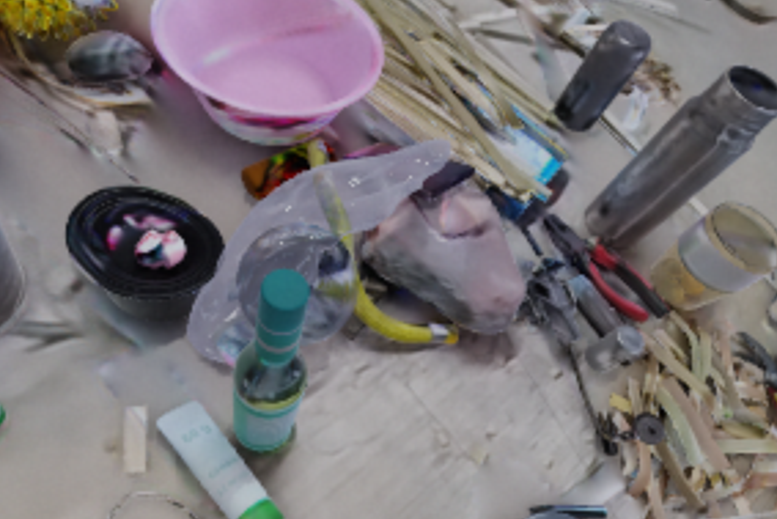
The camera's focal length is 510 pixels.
width of the metallic thermos flask near (737, 100): 2.9 inches.
which nearer the metallic thermos flask near (737, 100) or the pink basin: The metallic thermos flask.
camera depth of the black dish near (100, 215): 17.0 inches.
